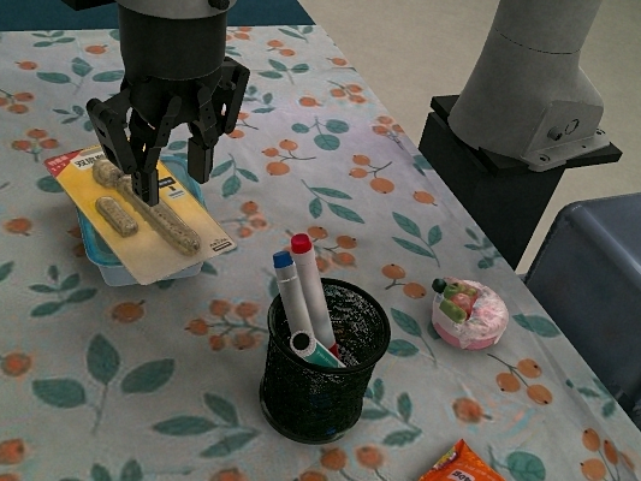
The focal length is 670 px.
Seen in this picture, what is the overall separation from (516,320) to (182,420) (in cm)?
33.3

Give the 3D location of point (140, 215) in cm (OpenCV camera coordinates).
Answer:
(-16.4, -2.2, 60.2)

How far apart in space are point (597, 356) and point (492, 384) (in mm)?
238

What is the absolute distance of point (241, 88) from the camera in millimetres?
544

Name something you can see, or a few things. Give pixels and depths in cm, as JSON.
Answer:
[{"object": "blue-capped marker", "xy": [300, 321], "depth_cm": 48.7}, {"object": "black mesh pen cup", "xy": [278, 376], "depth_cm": 48.4}, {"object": "toy cake", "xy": [478, 306], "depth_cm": 61.2}, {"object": "blue lid", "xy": [98, 251], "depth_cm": 56.3}, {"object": "plastic container", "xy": [119, 275], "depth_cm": 58.5}]

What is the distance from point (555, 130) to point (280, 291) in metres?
0.51

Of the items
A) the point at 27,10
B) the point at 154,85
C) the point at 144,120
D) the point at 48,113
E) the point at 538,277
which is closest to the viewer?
the point at 154,85

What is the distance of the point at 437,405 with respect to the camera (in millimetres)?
561

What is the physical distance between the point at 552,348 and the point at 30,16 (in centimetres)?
83.3

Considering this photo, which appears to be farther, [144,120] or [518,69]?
[518,69]

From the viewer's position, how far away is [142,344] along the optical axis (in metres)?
0.56

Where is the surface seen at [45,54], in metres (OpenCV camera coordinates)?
(-0.367, -0.247, 0.882)

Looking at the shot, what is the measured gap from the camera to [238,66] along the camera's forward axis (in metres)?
0.54

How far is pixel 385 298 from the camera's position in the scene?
64.4cm

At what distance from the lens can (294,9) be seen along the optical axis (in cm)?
111.5

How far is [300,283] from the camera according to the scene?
0.49m

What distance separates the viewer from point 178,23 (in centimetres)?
43.4
